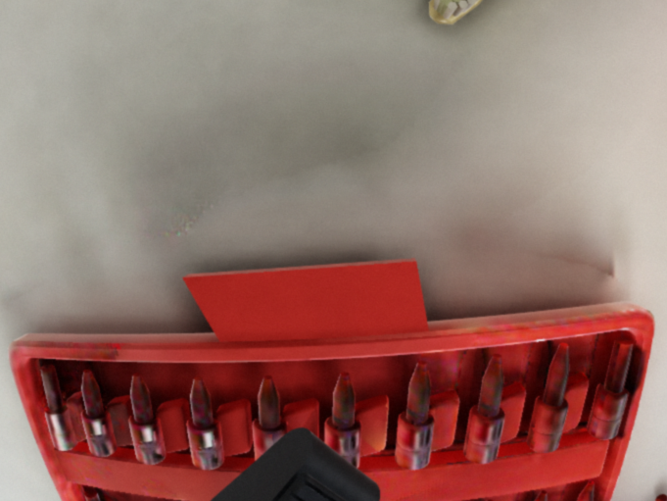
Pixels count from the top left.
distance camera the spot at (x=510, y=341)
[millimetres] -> 122 millimetres
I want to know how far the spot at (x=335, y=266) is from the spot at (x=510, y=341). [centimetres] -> 5.7 centimetres
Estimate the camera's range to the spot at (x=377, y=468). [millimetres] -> 140 millimetres
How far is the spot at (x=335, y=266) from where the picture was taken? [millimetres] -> 124 millimetres
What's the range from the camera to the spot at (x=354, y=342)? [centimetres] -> 12.6 centimetres
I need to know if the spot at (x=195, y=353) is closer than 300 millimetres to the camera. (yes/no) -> yes
